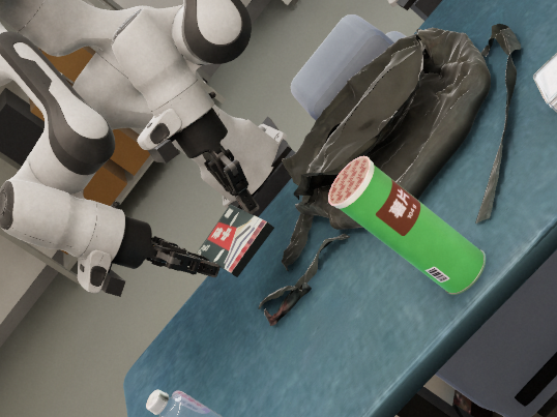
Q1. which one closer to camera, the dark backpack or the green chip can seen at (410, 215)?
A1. The green chip can

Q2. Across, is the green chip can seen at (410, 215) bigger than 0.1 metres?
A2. Nope

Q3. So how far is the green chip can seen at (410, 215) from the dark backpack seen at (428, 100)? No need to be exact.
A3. 0.4 metres

